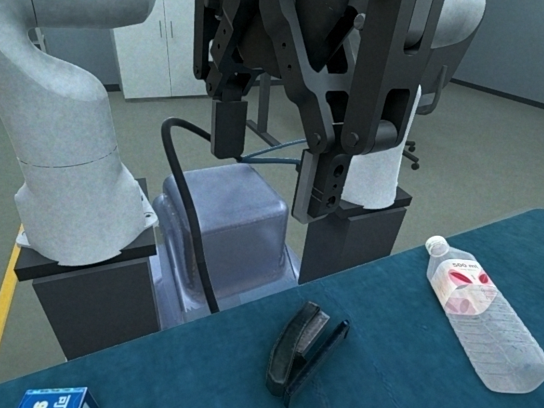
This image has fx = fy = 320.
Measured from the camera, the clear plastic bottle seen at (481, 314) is 14 inches away.
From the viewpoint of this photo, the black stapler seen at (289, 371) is 13 inches away.
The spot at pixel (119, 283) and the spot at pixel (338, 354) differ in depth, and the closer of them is the spot at pixel (338, 354).
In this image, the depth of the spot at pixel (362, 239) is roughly 25 inches.
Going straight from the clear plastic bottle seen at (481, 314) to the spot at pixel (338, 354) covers 7 inches.
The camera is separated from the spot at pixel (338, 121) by 6 inches.
